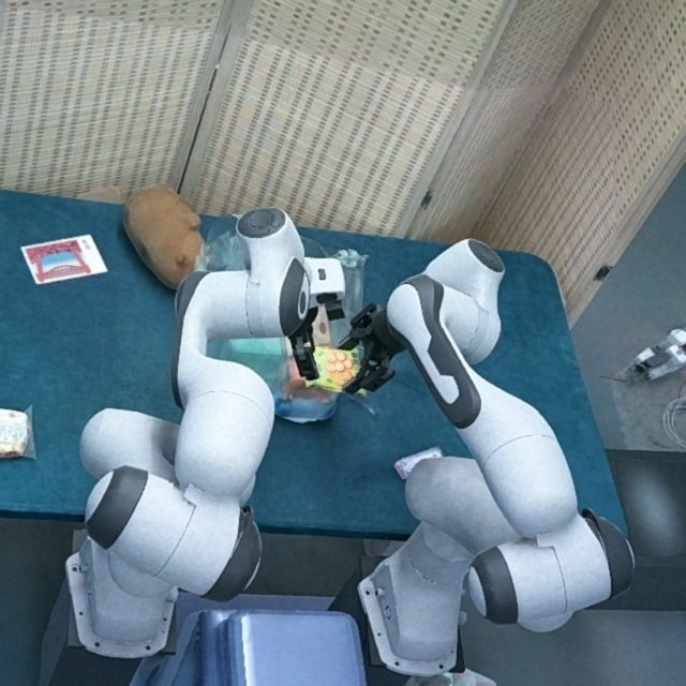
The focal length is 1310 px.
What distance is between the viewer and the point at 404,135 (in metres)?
2.673

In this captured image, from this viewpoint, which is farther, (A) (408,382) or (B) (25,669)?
(B) (25,669)

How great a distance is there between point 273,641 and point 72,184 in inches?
44.76

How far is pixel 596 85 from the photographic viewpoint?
2.889 meters

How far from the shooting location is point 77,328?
2.409 m

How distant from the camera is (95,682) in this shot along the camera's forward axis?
231.9 cm

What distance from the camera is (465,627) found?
3.187 meters

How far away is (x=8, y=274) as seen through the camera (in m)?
2.431

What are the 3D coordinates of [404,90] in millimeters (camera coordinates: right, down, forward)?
(122, -500, 2597)

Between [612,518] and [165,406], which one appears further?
[612,518]

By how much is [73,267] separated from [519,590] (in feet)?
3.909

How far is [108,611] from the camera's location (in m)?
2.014

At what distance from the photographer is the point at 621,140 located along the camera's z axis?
9.098 ft

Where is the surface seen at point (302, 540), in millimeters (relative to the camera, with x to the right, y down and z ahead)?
(-98, 481, 3185)

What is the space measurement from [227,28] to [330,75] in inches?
8.89

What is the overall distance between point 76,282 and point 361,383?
69.6 centimetres
